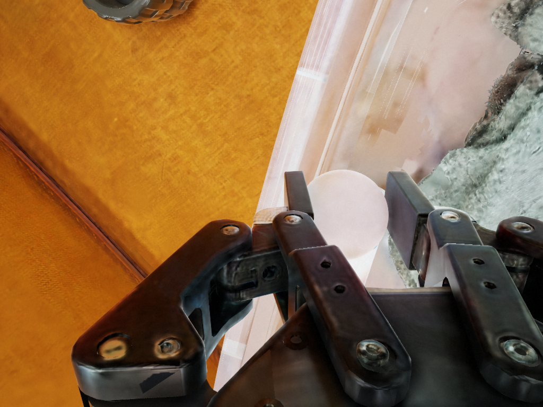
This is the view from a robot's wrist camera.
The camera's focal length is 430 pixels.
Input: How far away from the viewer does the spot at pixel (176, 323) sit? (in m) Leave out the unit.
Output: 0.085
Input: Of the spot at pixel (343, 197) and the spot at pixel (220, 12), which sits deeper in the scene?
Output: spot at pixel (220, 12)
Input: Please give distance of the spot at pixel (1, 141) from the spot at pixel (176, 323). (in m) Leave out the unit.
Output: 0.362
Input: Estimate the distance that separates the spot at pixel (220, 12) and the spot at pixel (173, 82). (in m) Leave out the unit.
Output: 0.065
